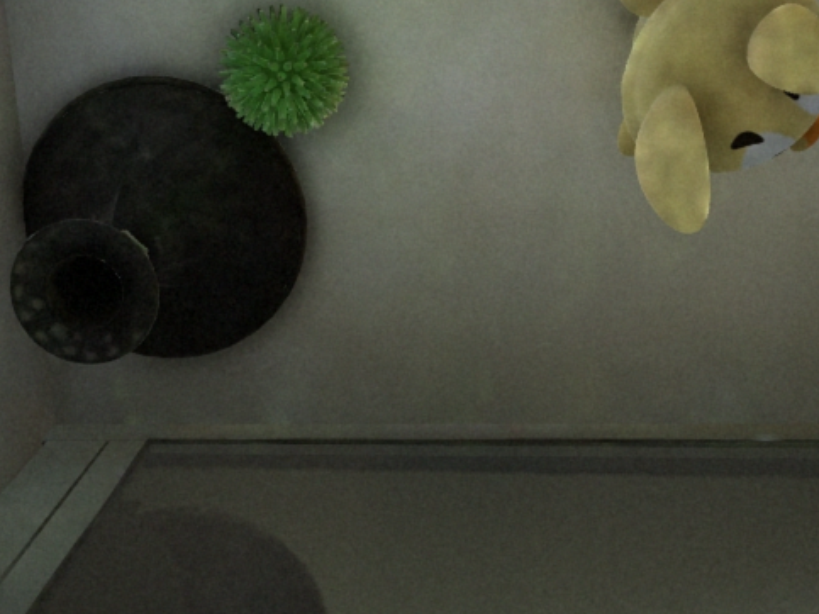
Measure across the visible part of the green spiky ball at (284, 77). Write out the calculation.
Real size ≈ 4.0 cm
Edges: (284, 5), (284, 135)
Apparent size = 135 − 5 = 130 px
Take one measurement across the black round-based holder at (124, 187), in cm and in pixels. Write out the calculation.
Real size ≈ 9.4 cm
Edges: (158, 75), (158, 357)
Apparent size = 357 − 75 = 282 px
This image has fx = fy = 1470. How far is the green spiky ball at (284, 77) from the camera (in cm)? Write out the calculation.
Distance from the camera = focal length × real size / apparent size = 1470 × 4.0 / 130 = 45.2 cm
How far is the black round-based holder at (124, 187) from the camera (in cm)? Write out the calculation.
Distance from the camera = focal length × real size / apparent size = 1470 × 9.4 / 282 = 49.0 cm
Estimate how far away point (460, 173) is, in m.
0.479
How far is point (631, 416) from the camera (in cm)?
50.3
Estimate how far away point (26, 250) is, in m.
0.398
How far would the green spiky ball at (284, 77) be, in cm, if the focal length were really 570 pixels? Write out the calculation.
Distance from the camera = focal length × real size / apparent size = 570 × 4.0 / 130 = 17.5 cm
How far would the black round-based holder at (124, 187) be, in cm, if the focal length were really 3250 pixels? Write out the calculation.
Distance from the camera = focal length × real size / apparent size = 3250 × 9.4 / 282 = 108.3 cm
